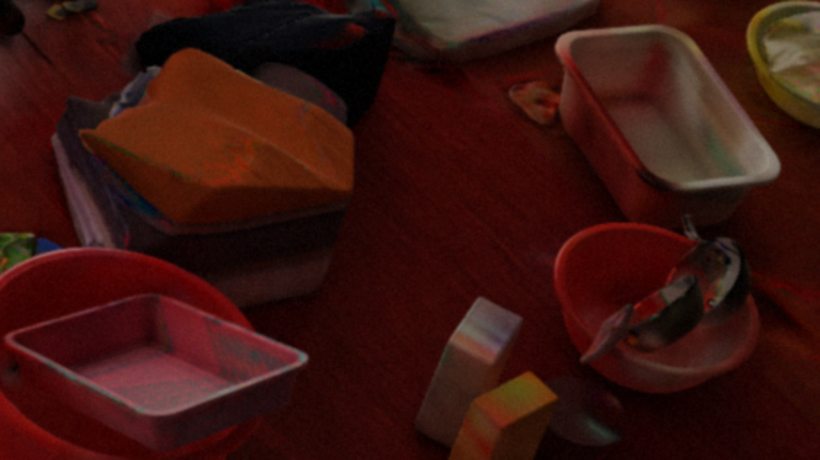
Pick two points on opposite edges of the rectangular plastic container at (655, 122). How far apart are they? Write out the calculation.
Physical size ≈ 31.0 cm
Opposite edges: (588, 30), (725, 219)
Apparent size = √((725 − 588)² + (219 − 30)²) = 233 px
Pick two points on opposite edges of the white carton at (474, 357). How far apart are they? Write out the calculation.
Physical size ≈ 17.2 cm
Opposite edges: (434, 439), (500, 307)
Apparent size = √((500 − 434)² + (439 − 307)²) = 148 px
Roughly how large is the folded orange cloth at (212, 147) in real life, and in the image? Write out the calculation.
Physical size ≈ 25.7 cm
Opposite edges: (129, 107), (326, 202)
Apparent size = √((326 − 129)² + (202 − 107)²) = 219 px
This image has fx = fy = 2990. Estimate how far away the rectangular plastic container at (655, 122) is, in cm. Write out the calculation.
Depth = focal length × physical size ÷ apparent size = 2990 × 31.0 ÷ 233 = 397.8 cm
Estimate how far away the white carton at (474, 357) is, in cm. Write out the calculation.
Depth = focal length × physical size ÷ apparent size = 2990 × 17.2 ÷ 148 = 347.5 cm
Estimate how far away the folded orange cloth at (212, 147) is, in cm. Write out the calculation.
Depth = focal length × physical size ÷ apparent size = 2990 × 25.7 ÷ 219 = 350.9 cm
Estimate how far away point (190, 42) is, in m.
3.795
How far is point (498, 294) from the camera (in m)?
3.676
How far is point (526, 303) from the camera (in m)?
3.676
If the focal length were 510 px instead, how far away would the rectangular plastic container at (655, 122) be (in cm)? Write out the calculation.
Depth = focal length × physical size ÷ apparent size = 510 × 31.0 ÷ 233 = 67.9 cm
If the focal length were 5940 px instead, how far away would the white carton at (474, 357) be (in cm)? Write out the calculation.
Depth = focal length × physical size ÷ apparent size = 5940 × 17.2 ÷ 148 = 690.3 cm
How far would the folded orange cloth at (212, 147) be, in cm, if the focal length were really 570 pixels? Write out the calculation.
Depth = focal length × physical size ÷ apparent size = 570 × 25.7 ÷ 219 = 66.9 cm
